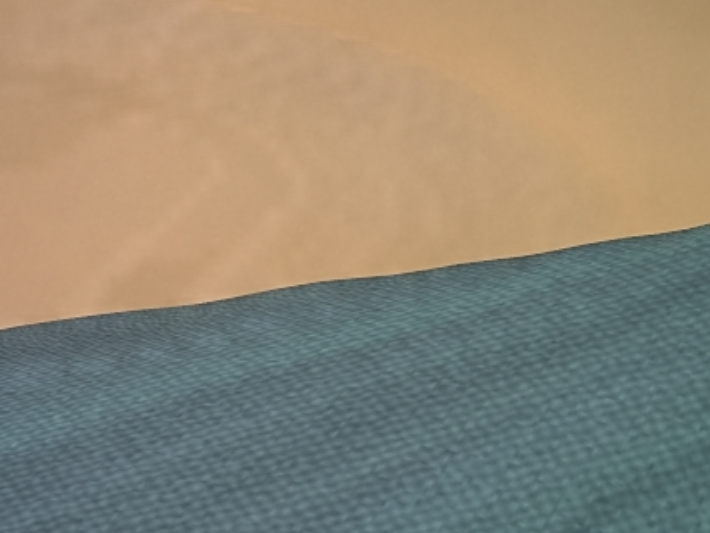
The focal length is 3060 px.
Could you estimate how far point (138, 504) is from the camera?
312 millimetres

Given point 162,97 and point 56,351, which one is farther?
point 162,97

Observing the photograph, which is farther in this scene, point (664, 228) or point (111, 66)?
point (111, 66)

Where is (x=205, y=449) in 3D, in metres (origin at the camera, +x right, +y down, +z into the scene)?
(-0.016, 0.019, 0.319)

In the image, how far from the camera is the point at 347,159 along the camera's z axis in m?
0.76

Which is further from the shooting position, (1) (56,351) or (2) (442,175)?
(2) (442,175)

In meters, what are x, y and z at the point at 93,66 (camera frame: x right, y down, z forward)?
(-0.069, -0.053, 0.808)

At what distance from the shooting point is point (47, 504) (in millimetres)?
315

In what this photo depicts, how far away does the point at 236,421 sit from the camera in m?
0.32

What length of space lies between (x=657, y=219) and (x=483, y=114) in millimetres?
58

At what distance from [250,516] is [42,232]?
45.7 cm

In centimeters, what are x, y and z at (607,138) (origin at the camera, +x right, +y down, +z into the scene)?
(6.3, -3.2, 76.4)

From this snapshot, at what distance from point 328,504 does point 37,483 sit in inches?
1.29

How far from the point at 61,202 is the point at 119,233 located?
22mm

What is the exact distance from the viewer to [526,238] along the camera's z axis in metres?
0.74

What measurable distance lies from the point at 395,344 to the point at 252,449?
0.02 metres

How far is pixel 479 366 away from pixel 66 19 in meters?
0.52

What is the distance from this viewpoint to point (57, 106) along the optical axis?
2.615ft

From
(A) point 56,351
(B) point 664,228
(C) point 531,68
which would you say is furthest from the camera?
(C) point 531,68

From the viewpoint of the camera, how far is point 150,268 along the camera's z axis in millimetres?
742

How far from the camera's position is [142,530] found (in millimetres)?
309

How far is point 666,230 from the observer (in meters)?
0.74

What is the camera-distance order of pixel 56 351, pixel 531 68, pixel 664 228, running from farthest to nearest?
pixel 531 68 → pixel 664 228 → pixel 56 351
